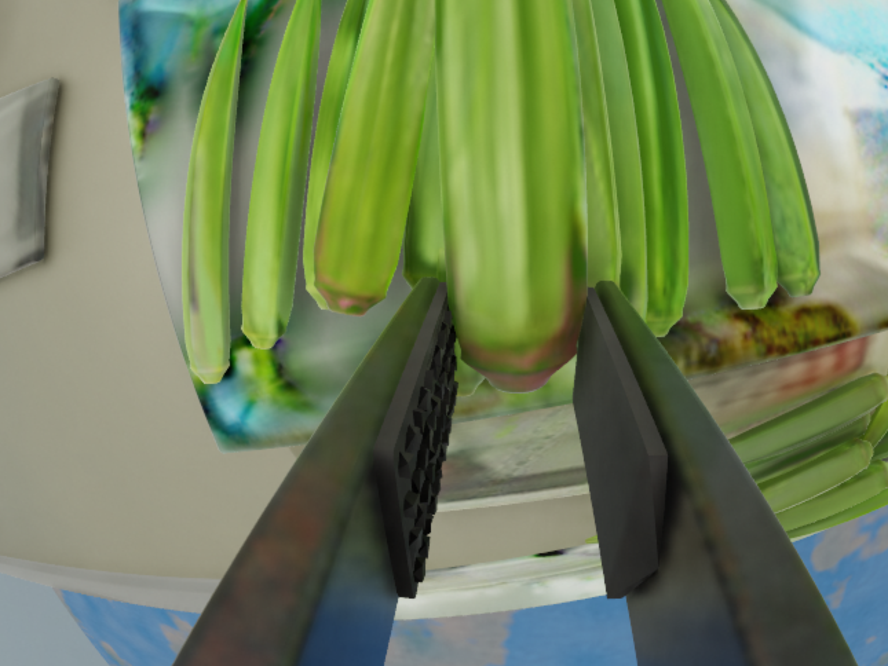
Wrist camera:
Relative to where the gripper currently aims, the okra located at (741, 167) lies seven centimetres right and three centimetres up.
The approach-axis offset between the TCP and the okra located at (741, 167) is six centimetres.
